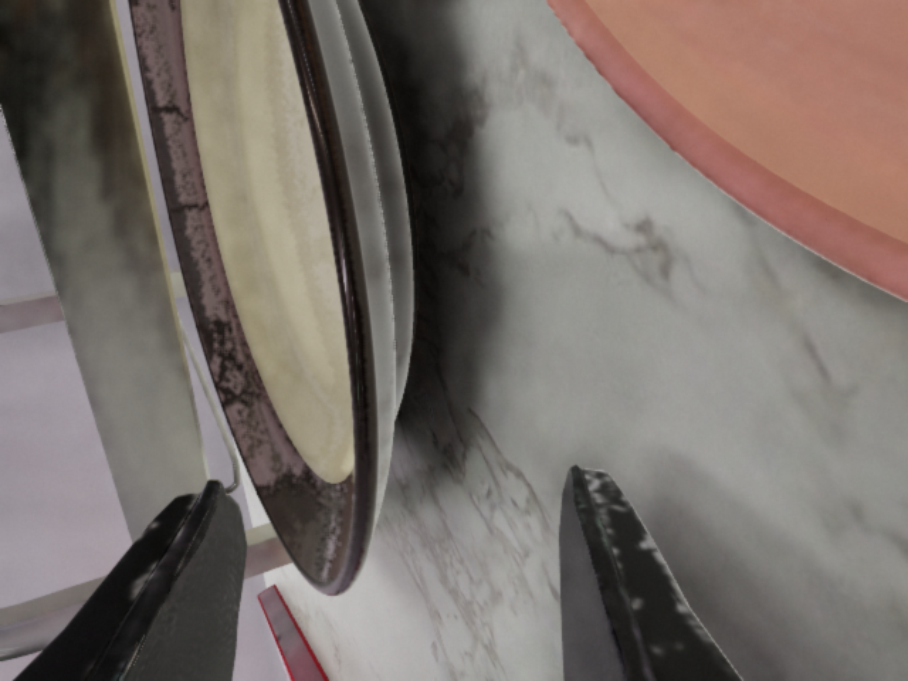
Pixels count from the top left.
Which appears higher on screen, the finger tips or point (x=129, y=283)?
Point (x=129, y=283) is higher in the shot.
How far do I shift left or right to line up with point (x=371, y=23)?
About 1.2cm left, I think.
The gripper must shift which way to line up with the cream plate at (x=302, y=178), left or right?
Looks like left.
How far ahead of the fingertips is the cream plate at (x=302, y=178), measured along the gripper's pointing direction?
13.3cm.
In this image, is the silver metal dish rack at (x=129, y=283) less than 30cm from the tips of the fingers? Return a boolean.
true
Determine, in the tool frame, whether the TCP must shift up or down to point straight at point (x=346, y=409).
You'd move down.
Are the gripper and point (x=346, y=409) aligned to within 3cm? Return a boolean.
false
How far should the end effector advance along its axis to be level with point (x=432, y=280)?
Around 7.8cm forward.
